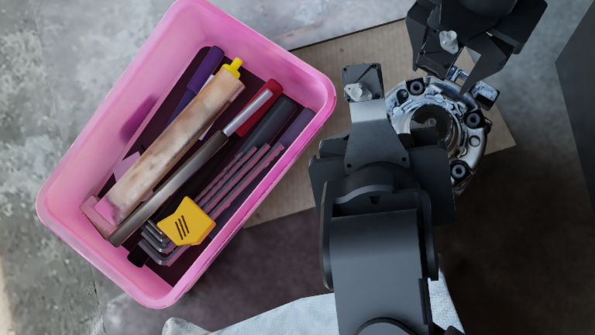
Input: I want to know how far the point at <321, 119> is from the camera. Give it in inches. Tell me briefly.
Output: The point at <321, 119> appears at a camera distance of 40.3 inches.
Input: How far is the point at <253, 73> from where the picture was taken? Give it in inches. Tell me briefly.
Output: The z-distance from the camera to the point at <253, 73> is 45.2 inches.
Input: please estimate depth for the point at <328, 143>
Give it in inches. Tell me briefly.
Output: From the viewpoint of this photo, the point at <328, 143> is 28.3 inches away.
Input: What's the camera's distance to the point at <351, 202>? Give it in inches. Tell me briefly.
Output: The distance between the lens and the point at <351, 202> is 25.8 inches.
